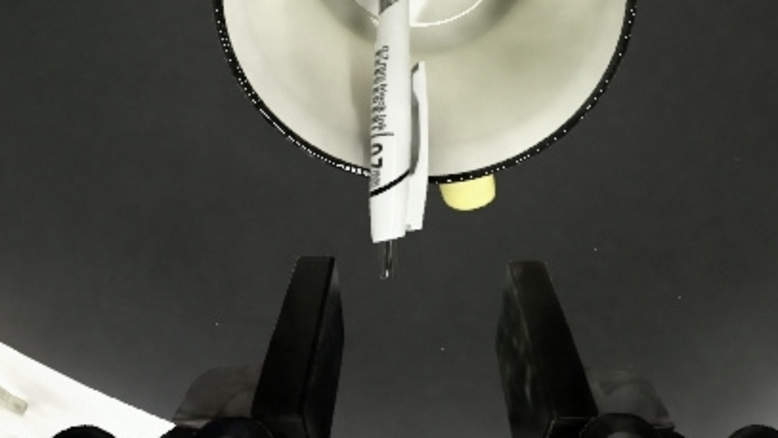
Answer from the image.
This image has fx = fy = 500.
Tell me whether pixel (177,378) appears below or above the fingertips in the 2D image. Below
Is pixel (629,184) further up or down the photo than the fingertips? Up
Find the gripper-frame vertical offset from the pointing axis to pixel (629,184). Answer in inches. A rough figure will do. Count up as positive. -2
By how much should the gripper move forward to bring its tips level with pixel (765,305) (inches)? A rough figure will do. 6
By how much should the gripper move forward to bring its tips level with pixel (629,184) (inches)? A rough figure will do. 5
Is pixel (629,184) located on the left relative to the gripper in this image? No
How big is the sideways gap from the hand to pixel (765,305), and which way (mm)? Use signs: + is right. 270
